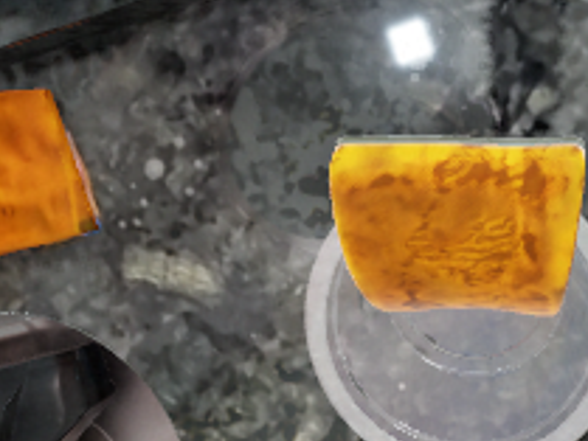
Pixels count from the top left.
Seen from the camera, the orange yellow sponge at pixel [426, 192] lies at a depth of 17.8 centimeters.
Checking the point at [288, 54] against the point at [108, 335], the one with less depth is the point at [288, 54].
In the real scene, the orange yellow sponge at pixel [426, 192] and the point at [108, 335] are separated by 19.6 centimeters, point to point.
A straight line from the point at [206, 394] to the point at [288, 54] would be 16.0 centimeters long.
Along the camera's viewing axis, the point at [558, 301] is 19.2 centimeters out.
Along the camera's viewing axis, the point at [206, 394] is 30.5 centimeters out.
